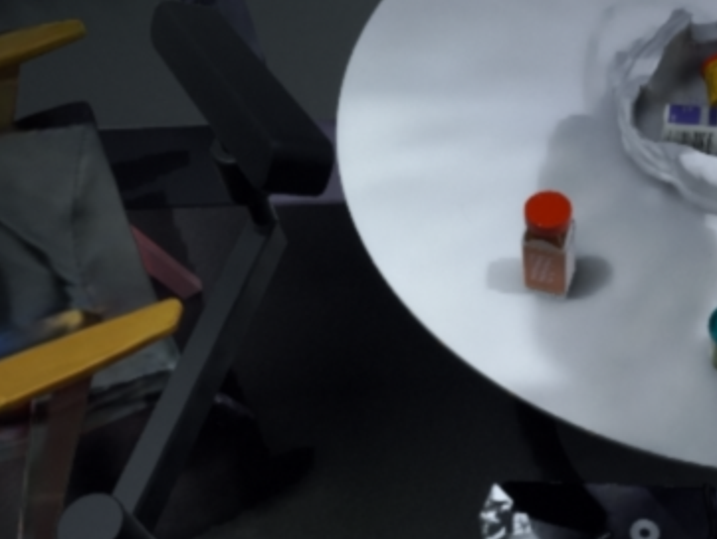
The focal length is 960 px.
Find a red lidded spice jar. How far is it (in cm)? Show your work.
Pixel: (555, 276)
Opposite edges: (522, 258), (573, 258)
Size in pixels = 573 − 522 = 51 px
Physical size ≈ 5.0 cm
Depth = focal length × physical size / size in pixels = 960 × 5.0 / 51 = 94.1 cm
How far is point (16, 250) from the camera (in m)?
1.508
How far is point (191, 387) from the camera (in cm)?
49.9
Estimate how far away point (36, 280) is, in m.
1.470
